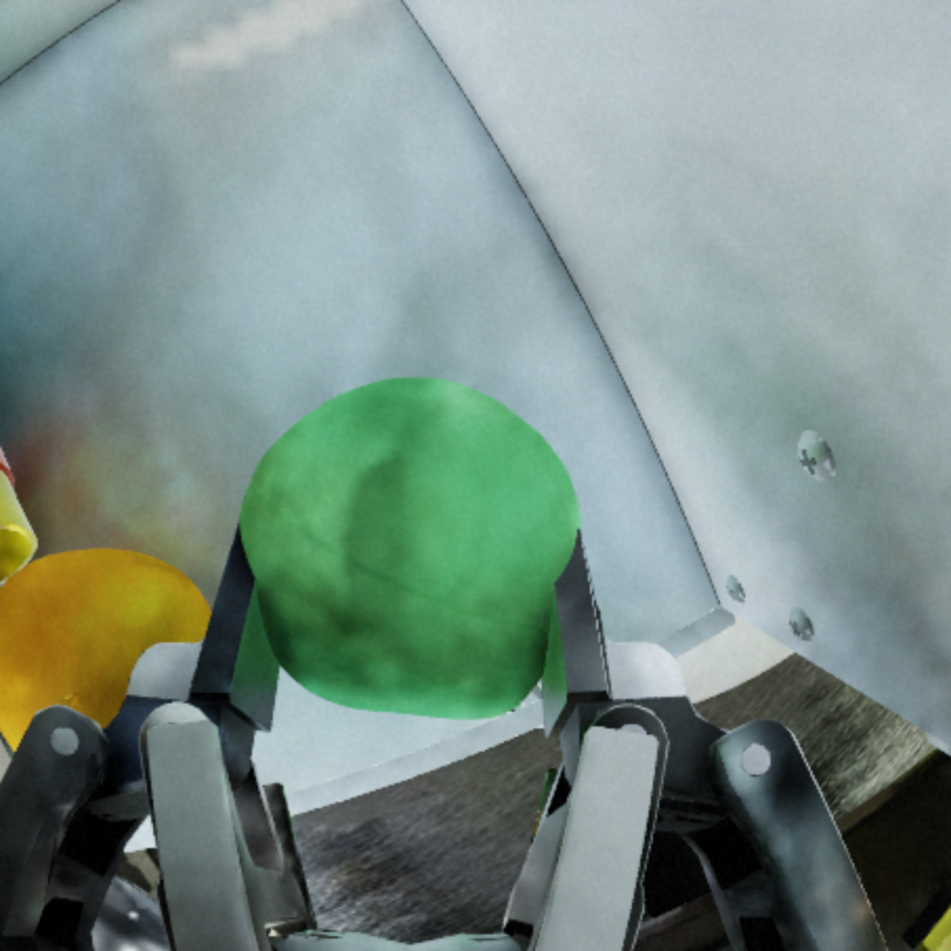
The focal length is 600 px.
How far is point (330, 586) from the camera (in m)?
0.081
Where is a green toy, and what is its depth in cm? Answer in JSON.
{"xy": [435, 490], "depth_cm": 8.4}
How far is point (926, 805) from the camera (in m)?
0.339
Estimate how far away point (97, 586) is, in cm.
11.0
